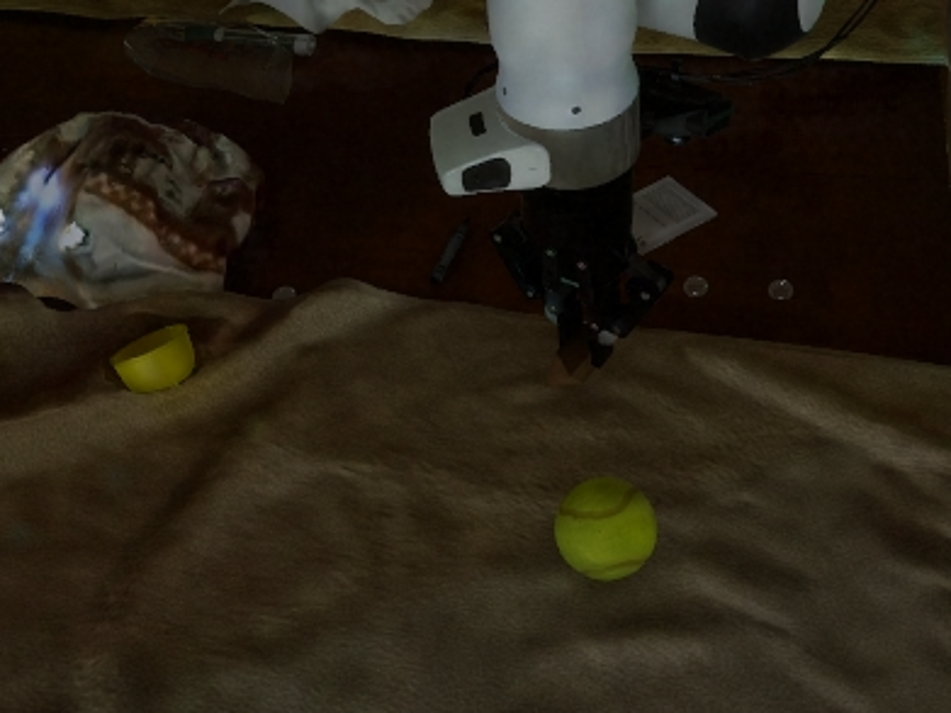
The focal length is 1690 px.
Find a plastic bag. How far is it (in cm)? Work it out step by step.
Pixel: (178, 42)
Endpoints: (127, 35), (291, 68)
Size in pixels = sqrt((291 - 127)**2 + (68 - 35)**2) = 167 px
Actual size ~ 15.8 cm
Depth = focal length * actual size / size in pixels = 1690 * 15.8 / 167 = 159.9 cm
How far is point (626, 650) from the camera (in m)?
1.032
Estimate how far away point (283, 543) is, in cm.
111.0
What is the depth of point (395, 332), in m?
1.258
